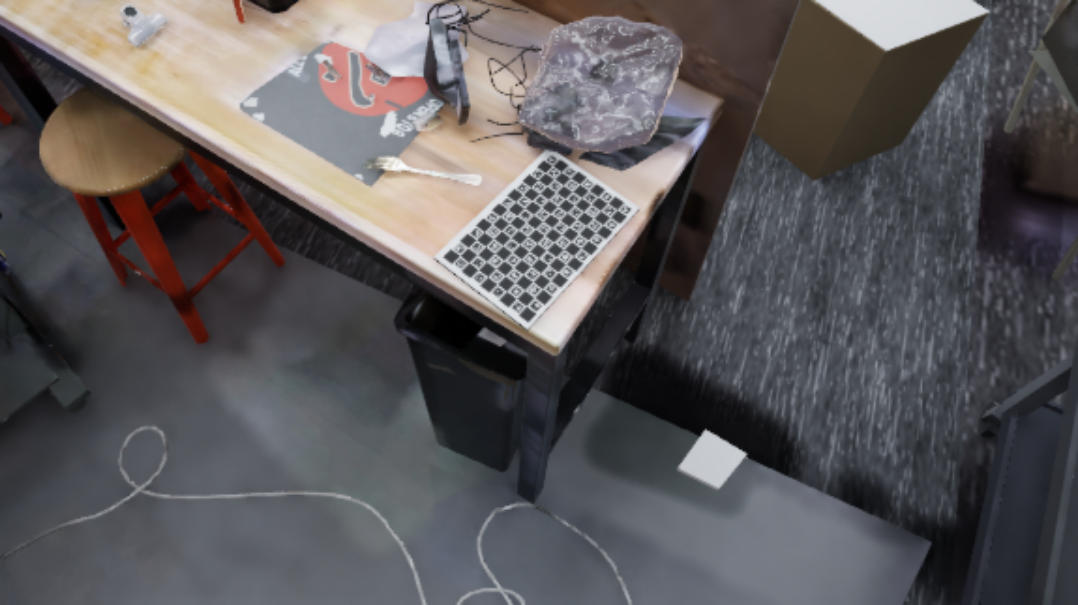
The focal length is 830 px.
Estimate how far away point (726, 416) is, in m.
2.237
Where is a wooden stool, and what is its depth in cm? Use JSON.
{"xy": [102, 135], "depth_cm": 184.6}
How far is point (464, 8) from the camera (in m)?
1.632
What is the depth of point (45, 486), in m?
2.085
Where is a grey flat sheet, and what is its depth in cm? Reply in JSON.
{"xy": [308, 105], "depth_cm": 149.2}
